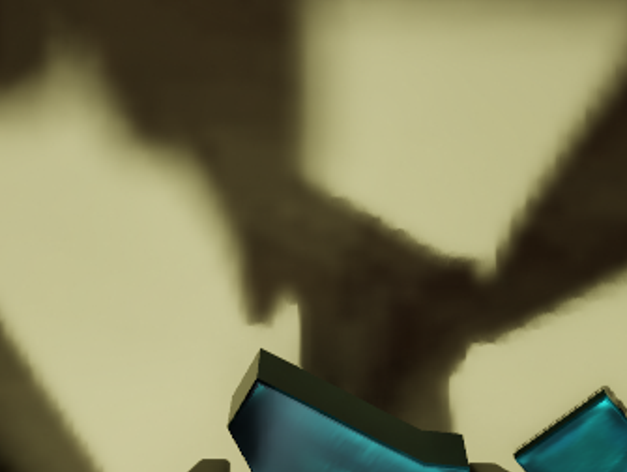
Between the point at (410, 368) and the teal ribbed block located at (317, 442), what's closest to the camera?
The teal ribbed block located at (317, 442).
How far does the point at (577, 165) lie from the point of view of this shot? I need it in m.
0.113 meters.
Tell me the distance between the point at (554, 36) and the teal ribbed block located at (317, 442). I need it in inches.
2.3 inches.
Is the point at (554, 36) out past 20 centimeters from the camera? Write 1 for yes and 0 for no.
0
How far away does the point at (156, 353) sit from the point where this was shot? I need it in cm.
12.9 centimeters.
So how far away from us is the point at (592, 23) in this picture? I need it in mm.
104 millimeters.
